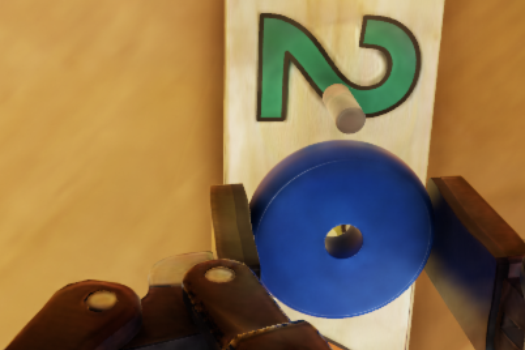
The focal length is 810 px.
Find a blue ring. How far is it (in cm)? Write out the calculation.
Location: (293, 233)
Opposite edges: (328, 139), (360, 315)
Span in the image = sqrt((360 - 328)**2 + (315 - 139)**2) = 179 px
Physical span ~ 3.8 cm
Distance from the camera = focal length * physical span / span in the image = 810 * 3.8 / 179 = 17.2 cm
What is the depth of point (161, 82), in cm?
21.8
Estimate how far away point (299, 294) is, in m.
0.166
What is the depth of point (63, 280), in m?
0.240
